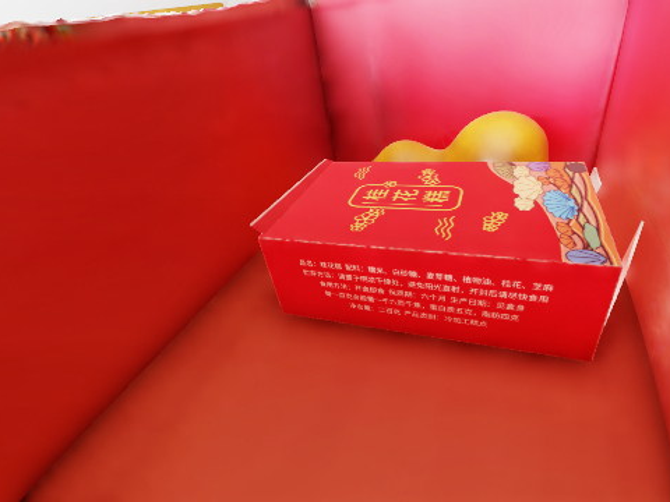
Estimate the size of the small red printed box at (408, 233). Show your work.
Real span ~ 12.6 cm
Opposite edges: (265, 211), (628, 268)
Span in the image = sqrt((628 - 265)**2 + (268 - 211)**2) = 367 px
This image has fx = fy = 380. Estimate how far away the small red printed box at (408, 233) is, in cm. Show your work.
Distance = focal length * real span / span in the image = 380 * 12.6 / 367 = 13.0 cm
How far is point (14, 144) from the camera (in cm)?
10.5
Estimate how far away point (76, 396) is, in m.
0.126
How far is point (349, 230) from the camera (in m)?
0.138
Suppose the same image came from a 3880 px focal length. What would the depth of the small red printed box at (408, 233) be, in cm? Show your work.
Distance = focal length * real span / span in the image = 3880 * 12.6 / 367 = 133.2 cm
